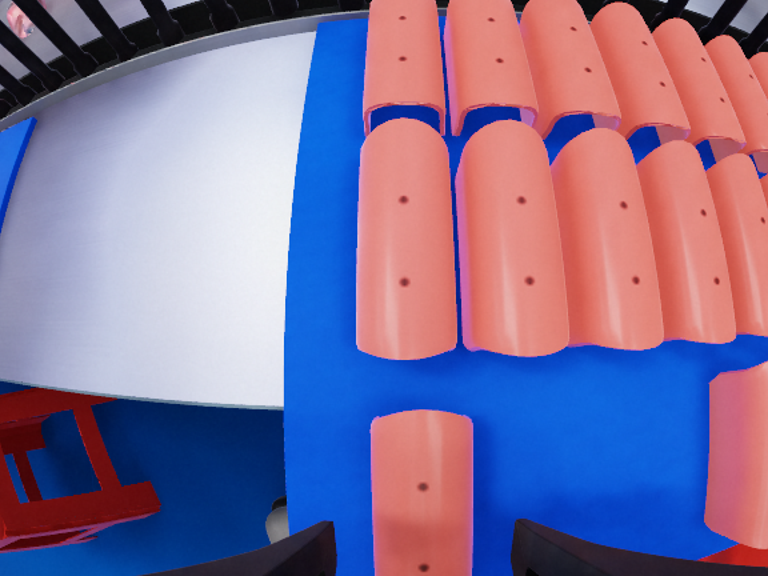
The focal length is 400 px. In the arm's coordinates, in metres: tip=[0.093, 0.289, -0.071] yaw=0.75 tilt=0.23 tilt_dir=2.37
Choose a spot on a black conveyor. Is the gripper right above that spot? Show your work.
Black conveyor: pixel (63, 40)
Where the gripper would land: (424, 534)
Offset right in the picture ≈ -0.231 m
Offset up in the picture ≈ 0.242 m
Picture right, in the arm's axes = (cos(yaw), sin(yaw)) = (cos(0.75), sin(0.75)) = (0.732, 0.682)
Picture up, in the arm's axes = (-sin(yaw), cos(yaw)) = (-0.682, 0.732)
Move = offset right * picture right + offset up * picture up = -0.231 * (0.732, 0.682) + 0.242 * (-0.682, 0.732) = (-0.334, 0.020) m
Goal = tip + move = (0.093, 0.289) + (-0.334, 0.020) = (-0.241, 0.309) m
Length of the move = sqrt((-0.334)^2 + 0.020^2) = 0.335 m
Lined up (within 0.02 m)? 0.335 >= 0.02, so no
